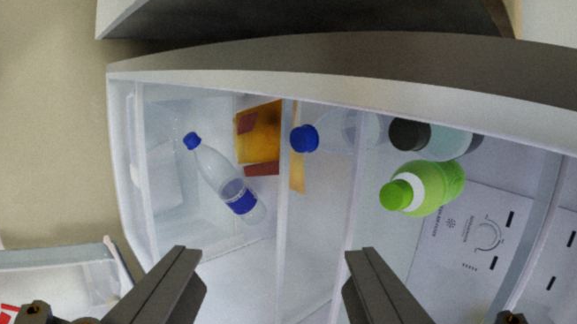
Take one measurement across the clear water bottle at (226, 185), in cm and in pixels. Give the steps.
Real size ≈ 6.7 cm
Edges: (217, 193), (240, 174)
Size in pixels = √((240 - 217)² + (193 - 174)²) = 30 px
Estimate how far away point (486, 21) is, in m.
0.289
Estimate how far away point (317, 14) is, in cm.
41.6
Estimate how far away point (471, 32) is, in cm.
37.2
